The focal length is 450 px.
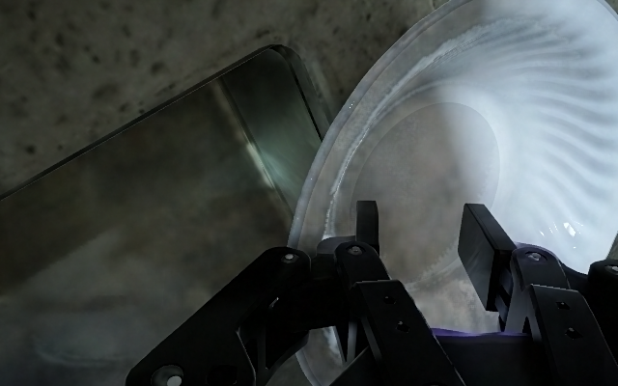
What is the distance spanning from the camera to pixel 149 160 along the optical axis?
0.301m

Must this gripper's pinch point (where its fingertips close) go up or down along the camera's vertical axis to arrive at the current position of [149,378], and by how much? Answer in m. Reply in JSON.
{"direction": "down", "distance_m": 0.022}

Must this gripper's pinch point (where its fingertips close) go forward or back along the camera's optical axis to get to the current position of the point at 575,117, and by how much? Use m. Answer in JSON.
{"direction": "forward", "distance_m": 0.032}

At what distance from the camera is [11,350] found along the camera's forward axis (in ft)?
0.992

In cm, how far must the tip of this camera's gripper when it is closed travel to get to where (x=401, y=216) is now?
3.3

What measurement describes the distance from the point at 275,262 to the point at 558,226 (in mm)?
172

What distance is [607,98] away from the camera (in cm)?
18.9

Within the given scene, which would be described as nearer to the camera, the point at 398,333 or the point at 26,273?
the point at 398,333

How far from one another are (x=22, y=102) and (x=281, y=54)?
9.0 centimetres

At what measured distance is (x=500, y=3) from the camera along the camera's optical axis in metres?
0.138

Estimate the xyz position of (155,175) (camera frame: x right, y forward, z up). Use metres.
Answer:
(-0.104, 0.307, 0.012)

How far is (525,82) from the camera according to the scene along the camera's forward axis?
193 mm

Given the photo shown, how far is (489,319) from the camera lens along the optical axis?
226mm

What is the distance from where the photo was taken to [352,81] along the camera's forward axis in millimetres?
173

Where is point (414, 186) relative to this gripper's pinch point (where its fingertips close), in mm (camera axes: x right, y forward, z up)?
(6, 30, 15)

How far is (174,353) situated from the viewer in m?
0.087

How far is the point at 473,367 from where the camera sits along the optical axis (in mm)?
86

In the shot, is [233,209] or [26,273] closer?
[26,273]

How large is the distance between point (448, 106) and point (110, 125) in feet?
0.440

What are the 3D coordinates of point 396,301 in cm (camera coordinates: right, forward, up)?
(1.9, 9.5, -2.3)

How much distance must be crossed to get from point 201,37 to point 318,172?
59 millimetres

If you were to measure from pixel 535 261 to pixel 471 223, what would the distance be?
0.114 ft

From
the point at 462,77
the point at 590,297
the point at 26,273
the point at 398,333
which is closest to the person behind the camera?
the point at 398,333

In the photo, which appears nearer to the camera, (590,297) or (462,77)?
(590,297)

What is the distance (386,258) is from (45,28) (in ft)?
0.513

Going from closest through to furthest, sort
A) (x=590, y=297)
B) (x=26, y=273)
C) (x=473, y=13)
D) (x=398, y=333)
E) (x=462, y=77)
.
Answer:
(x=398, y=333) → (x=590, y=297) → (x=473, y=13) → (x=462, y=77) → (x=26, y=273)

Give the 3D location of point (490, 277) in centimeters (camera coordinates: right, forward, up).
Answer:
(5.3, 13.3, -2.5)
